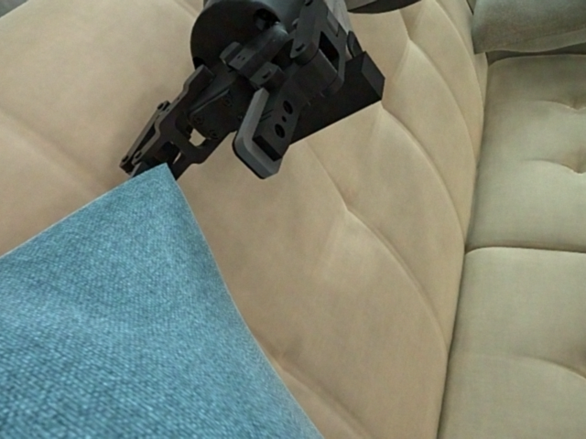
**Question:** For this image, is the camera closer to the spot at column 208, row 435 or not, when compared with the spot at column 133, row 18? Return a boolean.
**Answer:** true

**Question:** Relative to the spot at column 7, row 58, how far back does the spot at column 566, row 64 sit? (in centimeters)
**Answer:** 73.7 cm

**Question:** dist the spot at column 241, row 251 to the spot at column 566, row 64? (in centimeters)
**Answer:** 99.1 cm

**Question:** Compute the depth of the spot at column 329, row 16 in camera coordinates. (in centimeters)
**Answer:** 24.5 cm

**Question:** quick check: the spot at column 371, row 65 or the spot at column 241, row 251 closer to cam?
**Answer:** the spot at column 371, row 65

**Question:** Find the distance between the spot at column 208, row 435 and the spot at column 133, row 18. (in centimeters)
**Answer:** 36.3 cm

